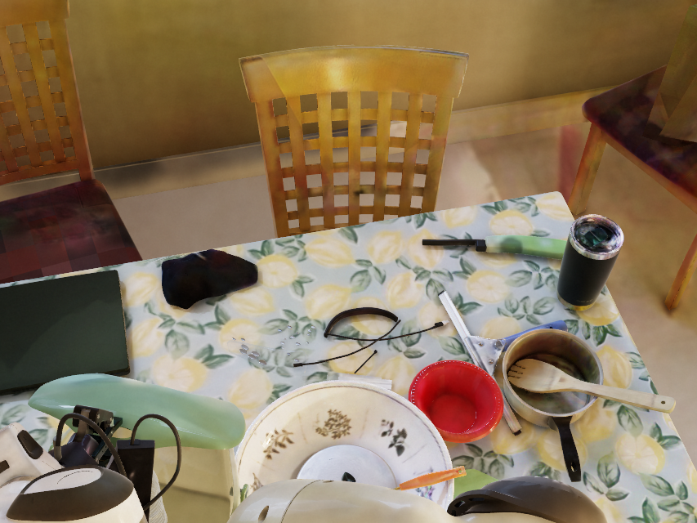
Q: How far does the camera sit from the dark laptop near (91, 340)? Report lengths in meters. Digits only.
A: 1.69
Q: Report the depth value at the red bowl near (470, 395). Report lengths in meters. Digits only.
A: 1.66
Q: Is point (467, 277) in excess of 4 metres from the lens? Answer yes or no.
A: No.
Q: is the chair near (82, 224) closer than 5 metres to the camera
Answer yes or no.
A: Yes.
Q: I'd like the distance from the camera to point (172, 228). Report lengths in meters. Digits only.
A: 2.83
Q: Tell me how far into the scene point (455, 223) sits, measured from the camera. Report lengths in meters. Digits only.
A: 1.90
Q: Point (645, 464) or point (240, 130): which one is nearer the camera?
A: point (645, 464)
